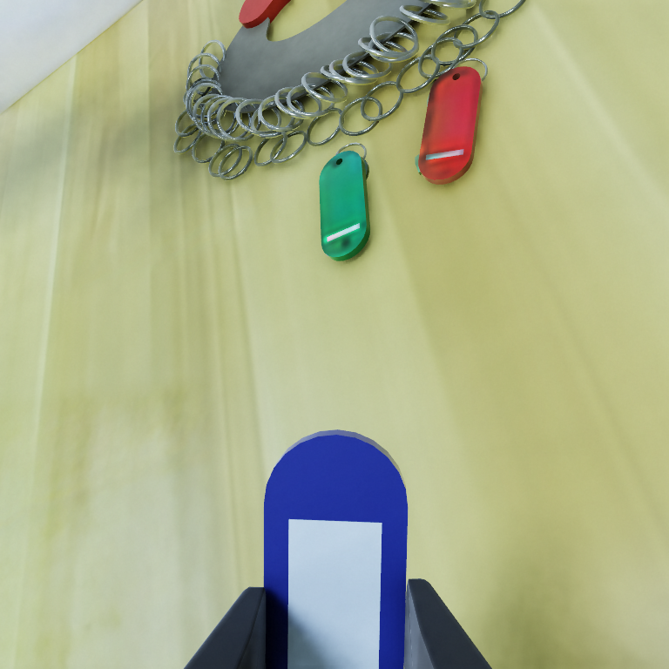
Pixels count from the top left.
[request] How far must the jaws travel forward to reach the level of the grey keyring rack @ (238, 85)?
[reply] Still 0.325 meters.
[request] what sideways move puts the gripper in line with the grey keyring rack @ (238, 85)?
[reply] Something like 0.061 meters left.
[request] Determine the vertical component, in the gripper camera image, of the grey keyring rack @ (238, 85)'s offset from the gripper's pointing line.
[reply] Around 0.065 meters up, I think.
